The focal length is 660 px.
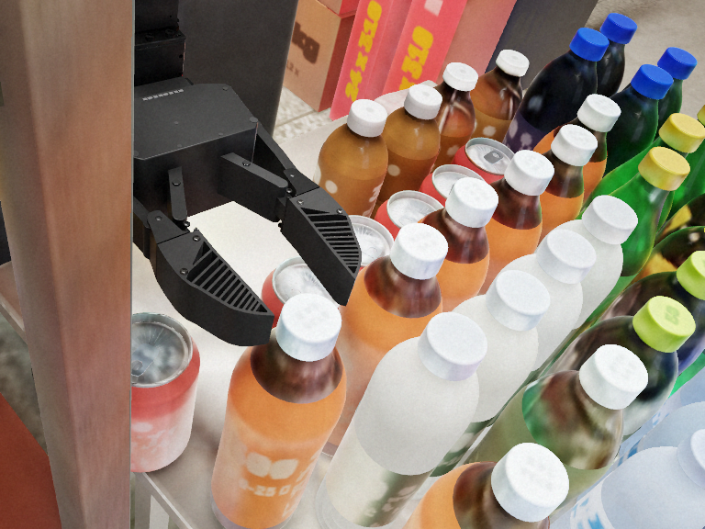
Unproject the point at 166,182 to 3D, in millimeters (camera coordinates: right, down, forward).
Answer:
(-98, -43, 348)

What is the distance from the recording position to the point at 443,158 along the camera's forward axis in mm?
667

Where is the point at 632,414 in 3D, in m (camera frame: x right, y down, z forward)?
(0.173, 0.093, 0.410)

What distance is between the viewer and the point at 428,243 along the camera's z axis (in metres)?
0.38

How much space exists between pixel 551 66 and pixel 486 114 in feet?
0.30

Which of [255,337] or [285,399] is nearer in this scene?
[255,337]

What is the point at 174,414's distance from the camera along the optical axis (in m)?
0.42

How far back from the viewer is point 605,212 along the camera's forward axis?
0.43 meters

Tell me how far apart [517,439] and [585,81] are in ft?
1.19

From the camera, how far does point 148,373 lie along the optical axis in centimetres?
40.1

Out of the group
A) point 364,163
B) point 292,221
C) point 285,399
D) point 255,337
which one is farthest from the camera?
point 364,163

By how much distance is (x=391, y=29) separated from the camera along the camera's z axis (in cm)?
151.6

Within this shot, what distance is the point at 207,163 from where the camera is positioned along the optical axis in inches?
14.12

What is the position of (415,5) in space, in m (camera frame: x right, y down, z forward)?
(0.138, -0.567, 1.447)

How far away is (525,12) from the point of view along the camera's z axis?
170.6cm

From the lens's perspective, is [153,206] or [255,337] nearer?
[255,337]

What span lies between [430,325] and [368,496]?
5.40 inches

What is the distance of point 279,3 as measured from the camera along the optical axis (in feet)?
2.36

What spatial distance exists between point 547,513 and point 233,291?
0.17 meters

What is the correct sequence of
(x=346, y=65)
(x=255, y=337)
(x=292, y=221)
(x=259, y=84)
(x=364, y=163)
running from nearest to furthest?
1. (x=255, y=337)
2. (x=292, y=221)
3. (x=364, y=163)
4. (x=259, y=84)
5. (x=346, y=65)

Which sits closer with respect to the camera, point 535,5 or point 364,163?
point 364,163

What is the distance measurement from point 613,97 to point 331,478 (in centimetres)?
41.1

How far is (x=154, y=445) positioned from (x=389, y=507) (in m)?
0.16
